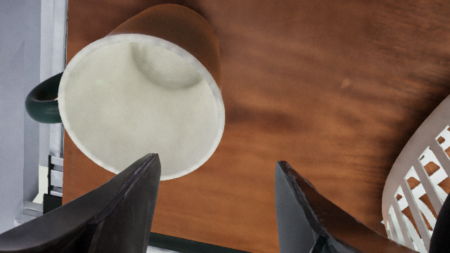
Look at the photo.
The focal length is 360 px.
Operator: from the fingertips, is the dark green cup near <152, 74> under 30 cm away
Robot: Yep
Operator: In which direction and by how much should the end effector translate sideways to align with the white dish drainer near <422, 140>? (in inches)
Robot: 6.3 in to the right.
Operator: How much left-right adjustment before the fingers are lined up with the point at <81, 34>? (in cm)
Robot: Should be 11.2 cm to the left.
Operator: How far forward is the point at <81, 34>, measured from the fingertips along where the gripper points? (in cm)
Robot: 14.6 cm in the pointing direction.
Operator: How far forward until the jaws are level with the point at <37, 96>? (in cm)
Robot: The point at <37, 96> is 6.5 cm ahead.
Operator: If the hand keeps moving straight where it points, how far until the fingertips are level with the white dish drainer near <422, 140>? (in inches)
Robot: The white dish drainer near <422, 140> is 3.7 in ahead.
